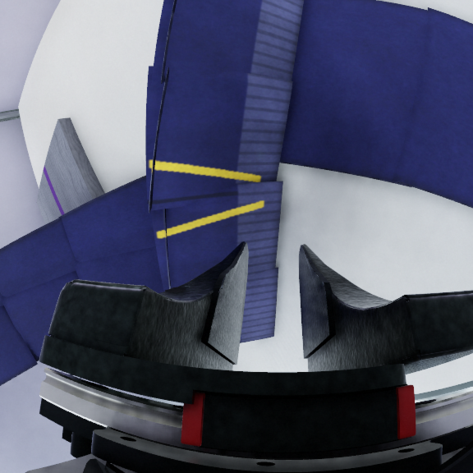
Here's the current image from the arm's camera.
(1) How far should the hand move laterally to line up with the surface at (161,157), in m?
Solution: left: 0.064 m
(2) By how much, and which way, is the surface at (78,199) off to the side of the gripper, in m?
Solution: left: 0.247 m
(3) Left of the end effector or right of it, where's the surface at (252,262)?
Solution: left
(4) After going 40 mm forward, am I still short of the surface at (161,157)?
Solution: no
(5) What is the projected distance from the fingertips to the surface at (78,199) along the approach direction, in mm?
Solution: approx. 104 mm
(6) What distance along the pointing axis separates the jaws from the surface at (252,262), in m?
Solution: approx. 0.013 m
